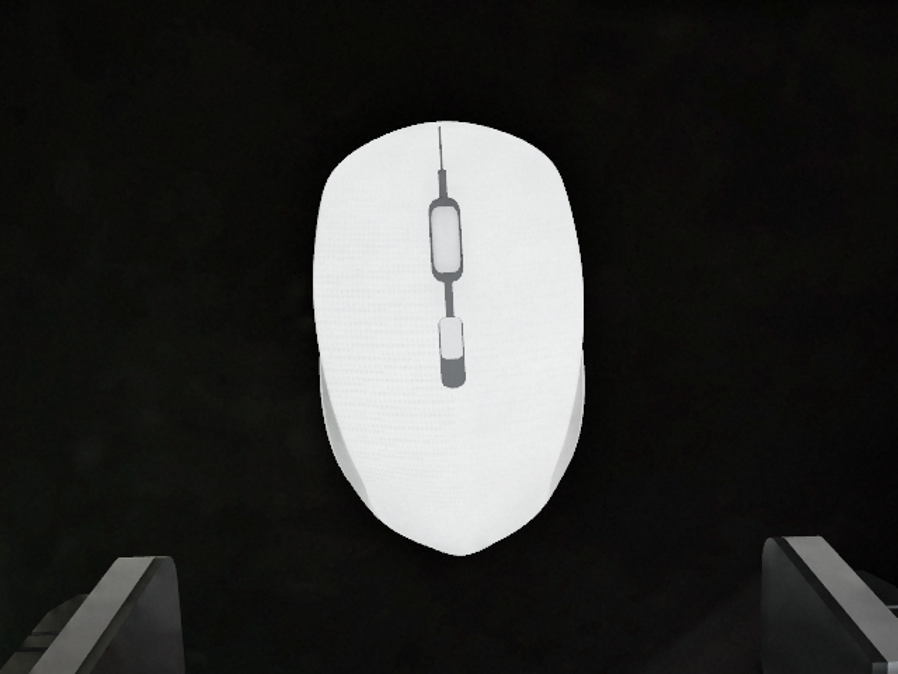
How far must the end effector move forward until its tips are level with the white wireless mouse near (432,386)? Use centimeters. 7.8 centimeters.
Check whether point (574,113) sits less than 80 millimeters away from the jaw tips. No.
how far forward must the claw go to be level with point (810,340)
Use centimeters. 11.0 centimeters.
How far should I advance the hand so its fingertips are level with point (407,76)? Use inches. 4.1 inches.
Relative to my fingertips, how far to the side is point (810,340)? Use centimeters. 8.6 centimeters to the right.
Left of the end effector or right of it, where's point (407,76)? Left.
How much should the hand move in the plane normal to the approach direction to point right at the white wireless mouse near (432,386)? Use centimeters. 0.6 centimeters to the left, 1.2 centimeters up.
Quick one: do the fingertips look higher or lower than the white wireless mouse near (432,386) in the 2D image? Lower.
